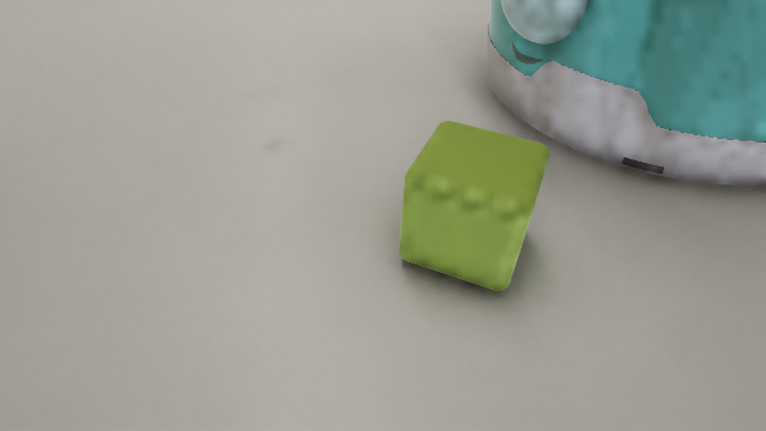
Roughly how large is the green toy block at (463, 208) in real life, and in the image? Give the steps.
Real size ≈ 3.4 cm
Edge pixels: (443, 272), (489, 130)
Apparent size = √((489 - 443)² + (272 - 130)²) = 149 px
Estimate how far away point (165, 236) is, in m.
0.12
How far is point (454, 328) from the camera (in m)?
0.10
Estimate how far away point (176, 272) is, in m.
0.11
